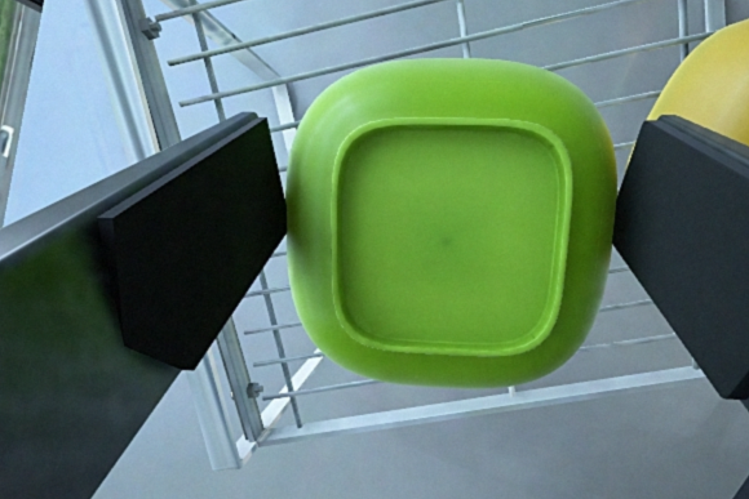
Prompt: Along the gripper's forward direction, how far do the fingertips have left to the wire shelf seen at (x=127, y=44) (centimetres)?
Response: Roughly 5.8 centimetres ahead of the tips.

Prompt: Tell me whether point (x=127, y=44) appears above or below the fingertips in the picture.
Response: Point (x=127, y=44) appears above the fingertips in the picture.

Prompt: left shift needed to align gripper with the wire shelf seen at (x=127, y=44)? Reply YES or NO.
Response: YES

